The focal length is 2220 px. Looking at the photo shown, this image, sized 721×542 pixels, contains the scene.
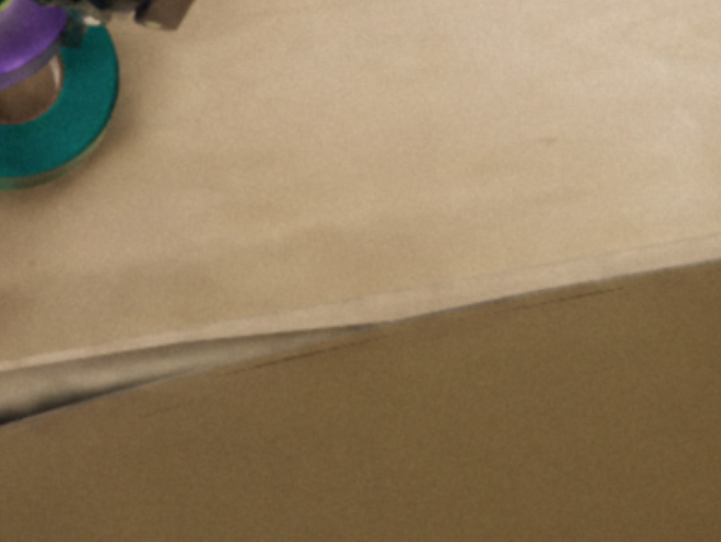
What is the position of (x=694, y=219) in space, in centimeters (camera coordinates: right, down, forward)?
(12.1, -1.8, 80.0)

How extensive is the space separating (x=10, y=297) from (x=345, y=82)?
14.0 centimetres

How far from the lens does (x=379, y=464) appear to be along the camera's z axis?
26.7cm

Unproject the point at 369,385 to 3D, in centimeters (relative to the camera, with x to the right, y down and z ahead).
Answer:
(0.1, 1.4, 26.8)

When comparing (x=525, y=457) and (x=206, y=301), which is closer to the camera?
(x=525, y=457)

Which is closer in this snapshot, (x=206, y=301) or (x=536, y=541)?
(x=536, y=541)

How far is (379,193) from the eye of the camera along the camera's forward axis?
78.3cm

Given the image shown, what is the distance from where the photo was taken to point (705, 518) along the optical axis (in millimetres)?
274

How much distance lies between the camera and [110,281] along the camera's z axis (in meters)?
0.763

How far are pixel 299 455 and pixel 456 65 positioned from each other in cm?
54.2

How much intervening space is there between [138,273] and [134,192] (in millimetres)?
29

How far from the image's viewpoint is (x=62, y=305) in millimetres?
759

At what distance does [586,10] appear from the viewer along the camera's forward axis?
0.809 metres

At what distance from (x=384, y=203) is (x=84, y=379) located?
0.510 m

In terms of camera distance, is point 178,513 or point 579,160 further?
point 579,160

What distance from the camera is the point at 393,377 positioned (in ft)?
0.883

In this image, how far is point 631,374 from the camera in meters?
0.275

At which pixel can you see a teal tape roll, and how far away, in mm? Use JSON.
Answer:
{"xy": [97, 80], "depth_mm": 754}
